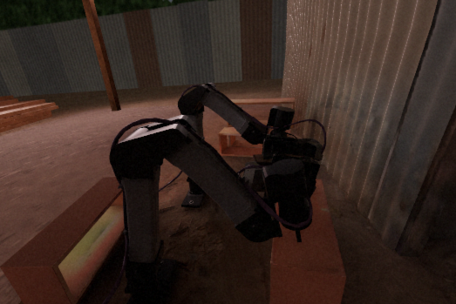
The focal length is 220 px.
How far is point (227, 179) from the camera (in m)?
0.369
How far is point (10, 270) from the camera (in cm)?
45.2
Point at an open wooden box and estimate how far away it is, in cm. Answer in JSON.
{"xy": [263, 102], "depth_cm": 124.3}
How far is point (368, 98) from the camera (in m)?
0.734
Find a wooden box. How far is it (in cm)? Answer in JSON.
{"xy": [37, 275], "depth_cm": 45.4}
